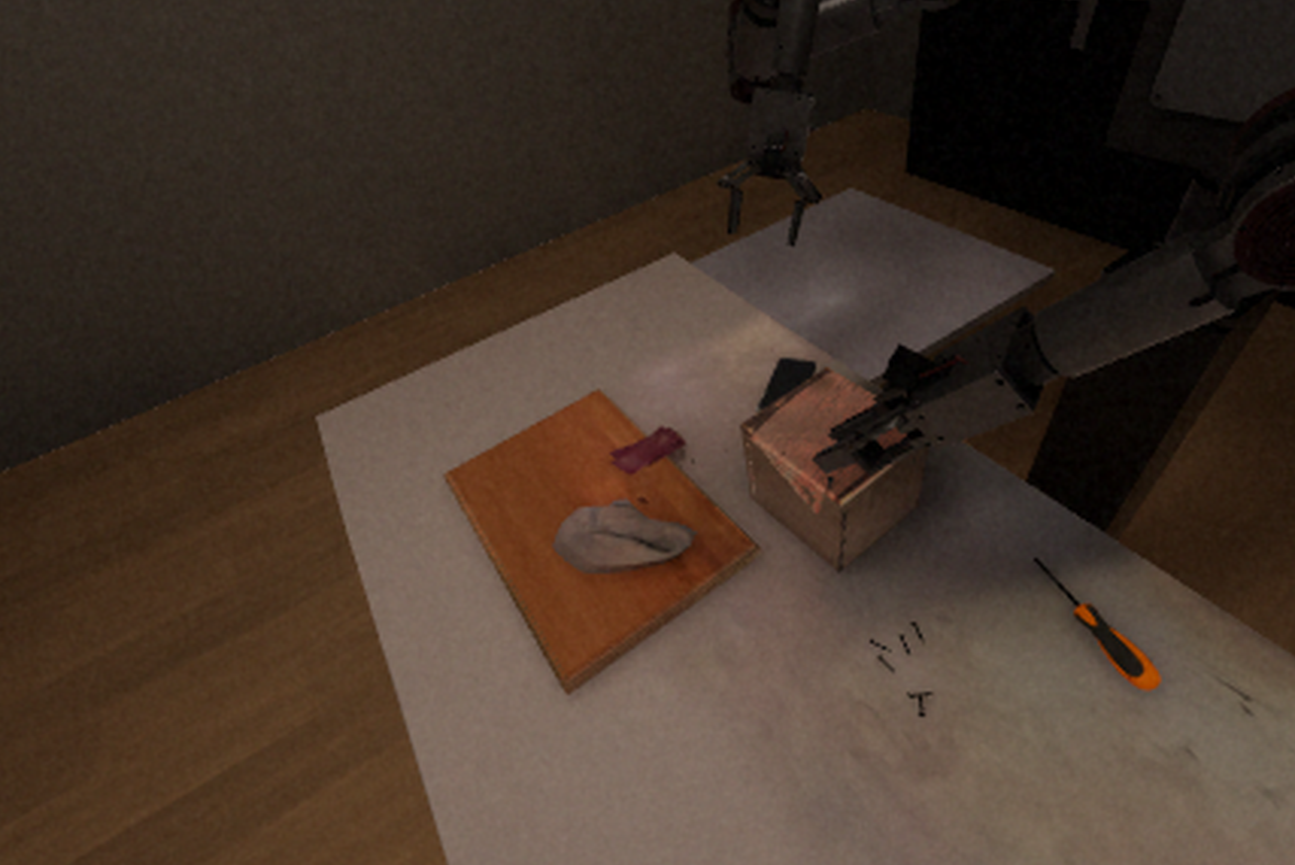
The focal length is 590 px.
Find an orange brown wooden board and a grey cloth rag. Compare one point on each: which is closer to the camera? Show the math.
Orange brown wooden board: pixel (535, 481), depth ≈ 88.2 cm
Grey cloth rag: pixel (611, 535), depth ≈ 77.5 cm
Depths: 77.5 < 88.2
Answer: grey cloth rag
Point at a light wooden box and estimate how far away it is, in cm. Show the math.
Location: (893, 502)
Opposite edges: (752, 499), (912, 510)
Size in the image = √((912 − 752)² + (510 − 499)²) = 160 px
Physical size ≈ 20.9 cm
Depth = focal length × physical size ÷ size in the image = 590 × 20.9 ÷ 160 = 77.1 cm
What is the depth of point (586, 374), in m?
1.078
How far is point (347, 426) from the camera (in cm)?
107.6
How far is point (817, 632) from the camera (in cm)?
68.7
